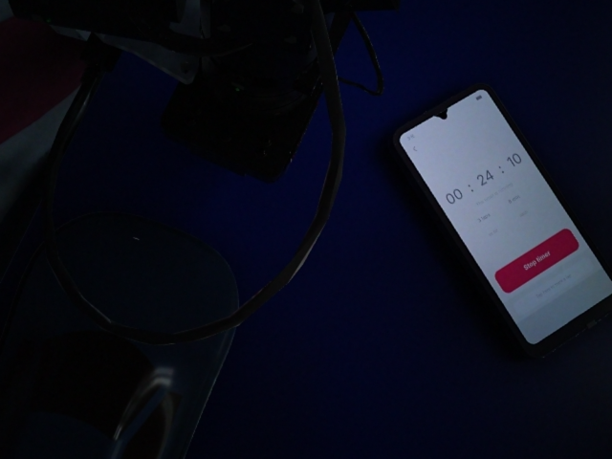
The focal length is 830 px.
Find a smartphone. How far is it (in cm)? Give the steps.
Location: (462, 144)
Endpoints: (434, 107), (579, 333)
Span in pixels = √((579 - 434)² + (333 - 107)²) = 269 px
True span ≈ 16.7 cm
Distance = focal length × true span / span in pixels = 830 × 16.7 / 269 = 51.5 cm
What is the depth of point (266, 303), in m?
0.51
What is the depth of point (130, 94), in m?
0.52
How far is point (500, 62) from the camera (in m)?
0.56
